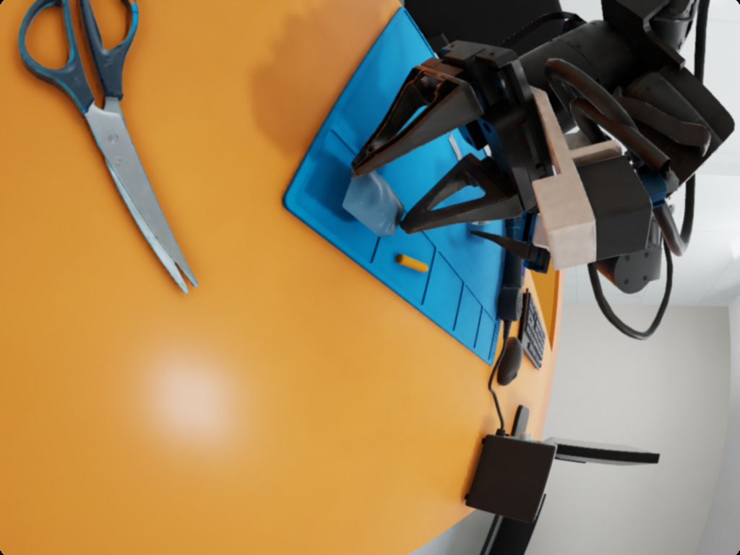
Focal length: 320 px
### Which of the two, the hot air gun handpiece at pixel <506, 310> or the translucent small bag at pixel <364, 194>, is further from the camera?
the hot air gun handpiece

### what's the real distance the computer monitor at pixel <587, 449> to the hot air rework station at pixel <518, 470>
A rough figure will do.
around 24 cm

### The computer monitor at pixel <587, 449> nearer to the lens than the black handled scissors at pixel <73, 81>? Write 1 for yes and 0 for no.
0

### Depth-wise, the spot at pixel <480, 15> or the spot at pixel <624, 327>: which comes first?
the spot at pixel <624, 327>

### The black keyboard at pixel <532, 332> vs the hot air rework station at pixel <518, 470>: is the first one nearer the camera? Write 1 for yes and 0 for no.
0

